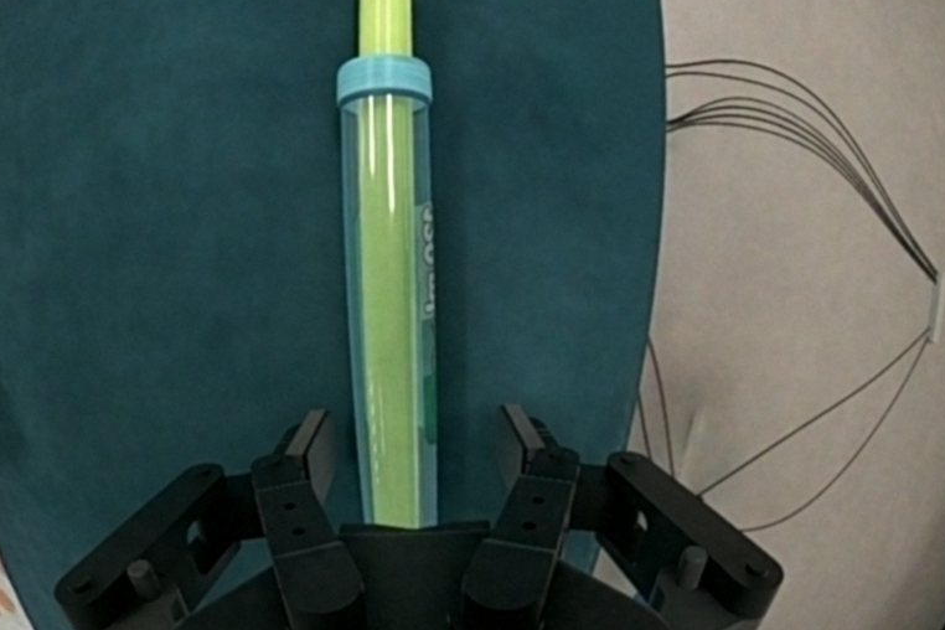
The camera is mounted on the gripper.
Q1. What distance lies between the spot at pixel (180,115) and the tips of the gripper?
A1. About 15.2 cm.

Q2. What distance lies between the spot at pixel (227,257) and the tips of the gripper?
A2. About 9.6 cm.

